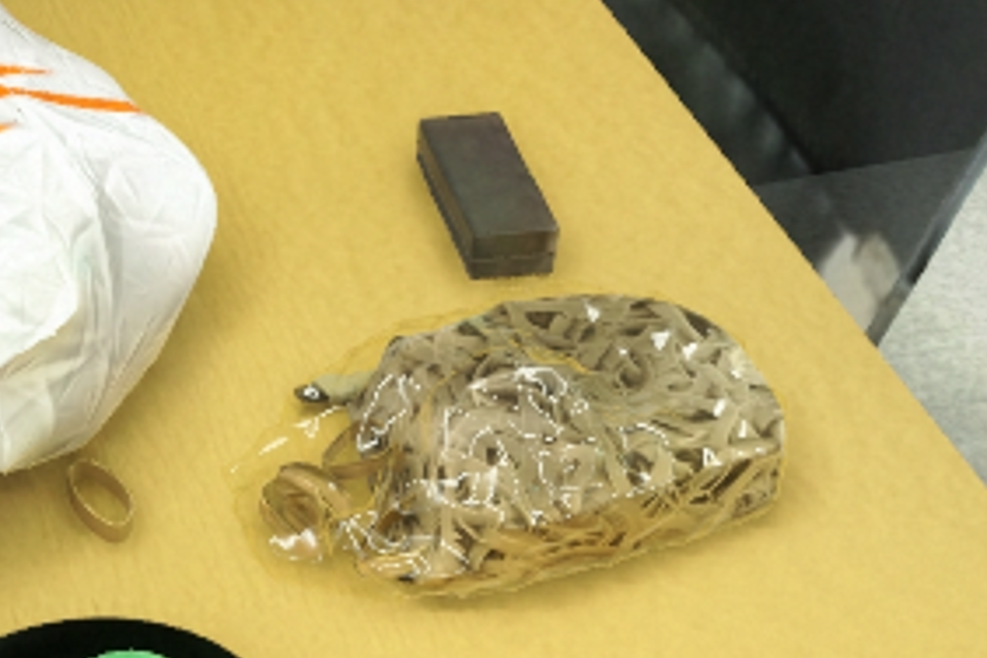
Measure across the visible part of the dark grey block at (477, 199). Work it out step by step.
Actual size ~ 5.7 cm
Edge pixels: (441, 216), (531, 175)
Size in pixels = sqrt((531 - 441)**2 + (216 - 175)**2) = 99 px
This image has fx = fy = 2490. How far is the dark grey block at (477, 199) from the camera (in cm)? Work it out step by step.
Distance from the camera = focal length * actual size / size in pixels = 2490 * 5.7 / 99 = 143.4 cm
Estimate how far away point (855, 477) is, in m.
1.29
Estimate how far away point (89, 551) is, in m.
1.22
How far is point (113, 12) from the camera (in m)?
1.58
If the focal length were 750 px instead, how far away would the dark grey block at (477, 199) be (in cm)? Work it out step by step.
Distance from the camera = focal length * actual size / size in pixels = 750 * 5.7 / 99 = 43.2 cm
